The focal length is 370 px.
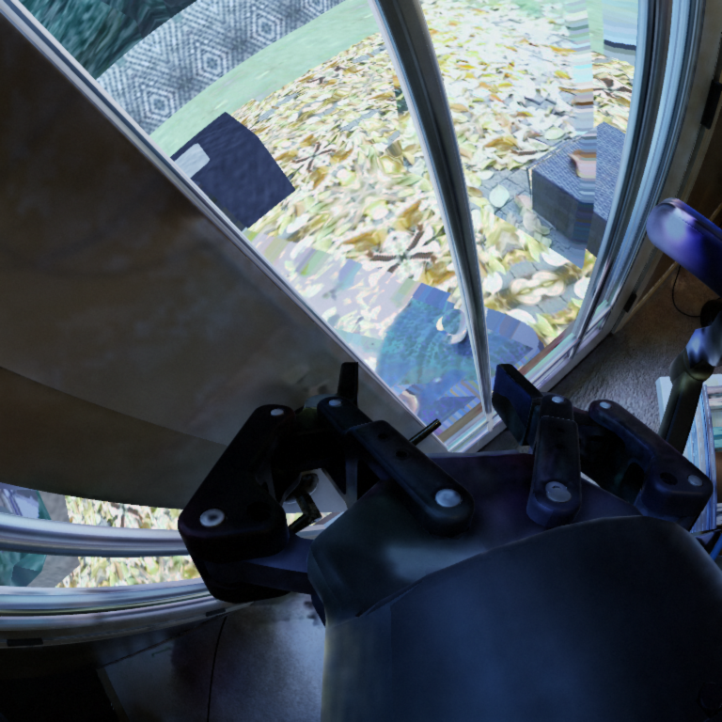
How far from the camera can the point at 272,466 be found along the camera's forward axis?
0.118 meters

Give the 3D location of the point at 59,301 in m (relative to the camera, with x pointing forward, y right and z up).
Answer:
(0.140, -0.148, 0.029)

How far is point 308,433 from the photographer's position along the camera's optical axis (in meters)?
0.115

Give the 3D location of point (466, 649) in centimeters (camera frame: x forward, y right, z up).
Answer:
(2.9, 1.1, -3.0)

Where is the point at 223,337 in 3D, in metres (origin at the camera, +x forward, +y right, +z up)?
(0.226, -0.087, 0.015)

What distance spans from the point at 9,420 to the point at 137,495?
0.553 ft

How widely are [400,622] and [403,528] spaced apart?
0.117 ft

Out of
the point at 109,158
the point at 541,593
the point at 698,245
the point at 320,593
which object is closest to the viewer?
the point at 541,593

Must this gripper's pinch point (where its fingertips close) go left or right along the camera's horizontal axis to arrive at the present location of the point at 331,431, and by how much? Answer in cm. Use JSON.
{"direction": "left", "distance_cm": 3.9}

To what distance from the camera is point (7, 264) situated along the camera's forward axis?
110mm

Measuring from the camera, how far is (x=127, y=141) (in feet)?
0.367

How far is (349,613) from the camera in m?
0.051

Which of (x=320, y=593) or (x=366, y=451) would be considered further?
(x=366, y=451)

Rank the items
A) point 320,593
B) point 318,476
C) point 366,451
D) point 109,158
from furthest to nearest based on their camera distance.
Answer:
point 318,476 → point 109,158 → point 366,451 → point 320,593

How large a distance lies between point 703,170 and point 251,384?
112.5cm

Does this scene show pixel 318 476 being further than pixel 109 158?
Yes

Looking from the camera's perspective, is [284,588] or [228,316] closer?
[284,588]

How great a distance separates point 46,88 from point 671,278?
183.9cm

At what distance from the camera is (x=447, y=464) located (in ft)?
0.306

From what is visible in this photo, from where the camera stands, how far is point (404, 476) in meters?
0.079

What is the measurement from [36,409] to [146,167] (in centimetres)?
16.5

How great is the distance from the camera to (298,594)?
1290mm

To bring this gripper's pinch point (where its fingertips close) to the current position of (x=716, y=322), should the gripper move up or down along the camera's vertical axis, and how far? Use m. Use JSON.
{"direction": "up", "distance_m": 0.033}

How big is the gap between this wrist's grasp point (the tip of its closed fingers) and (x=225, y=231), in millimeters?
127

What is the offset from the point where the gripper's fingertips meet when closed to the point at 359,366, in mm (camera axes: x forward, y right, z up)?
(176, -32, 3)

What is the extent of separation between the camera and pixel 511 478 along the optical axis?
0.282ft
